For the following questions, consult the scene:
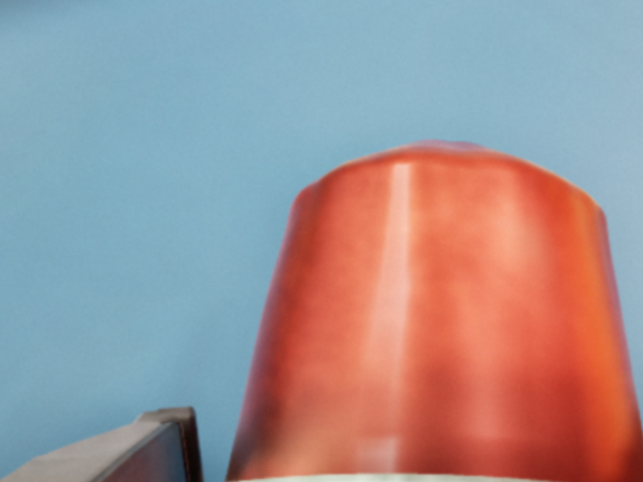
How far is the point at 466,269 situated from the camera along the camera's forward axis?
0.08 m

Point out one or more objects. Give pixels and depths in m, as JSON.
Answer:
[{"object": "red coffee capsule", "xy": [456, 433], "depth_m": 0.073}]

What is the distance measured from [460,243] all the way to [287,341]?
0.01m

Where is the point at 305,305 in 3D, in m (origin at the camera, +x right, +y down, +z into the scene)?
(-0.001, 0.004, 0.081)

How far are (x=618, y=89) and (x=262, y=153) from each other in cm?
4.4

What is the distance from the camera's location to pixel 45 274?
0.15 metres

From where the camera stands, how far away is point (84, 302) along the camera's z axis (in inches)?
5.84

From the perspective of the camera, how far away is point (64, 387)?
146mm

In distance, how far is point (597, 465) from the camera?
75 millimetres

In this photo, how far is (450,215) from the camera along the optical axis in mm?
80

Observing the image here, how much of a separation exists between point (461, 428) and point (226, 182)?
0.08m

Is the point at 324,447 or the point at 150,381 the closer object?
the point at 324,447

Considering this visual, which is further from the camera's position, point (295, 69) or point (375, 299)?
point (295, 69)

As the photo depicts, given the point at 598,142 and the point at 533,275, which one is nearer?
the point at 533,275

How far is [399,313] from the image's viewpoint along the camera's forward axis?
7.7 cm

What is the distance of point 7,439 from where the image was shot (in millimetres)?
145

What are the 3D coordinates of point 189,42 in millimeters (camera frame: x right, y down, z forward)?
(-16, -25, 157)
